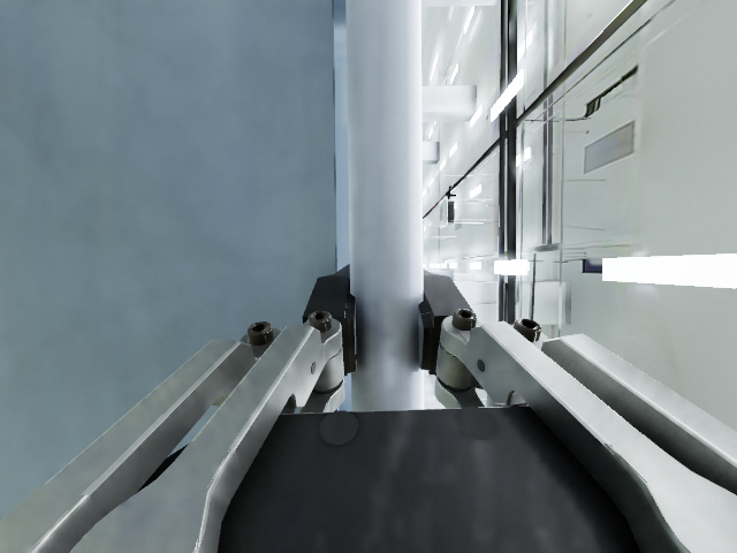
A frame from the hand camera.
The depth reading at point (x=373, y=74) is 0.08 meters.
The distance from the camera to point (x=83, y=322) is 0.16 meters.
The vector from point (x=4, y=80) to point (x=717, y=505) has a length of 0.30 meters.
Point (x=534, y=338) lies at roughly 0.06 meters from the camera.
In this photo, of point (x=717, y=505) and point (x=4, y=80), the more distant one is point (x=4, y=80).
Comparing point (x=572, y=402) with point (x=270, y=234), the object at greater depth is point (x=270, y=234).
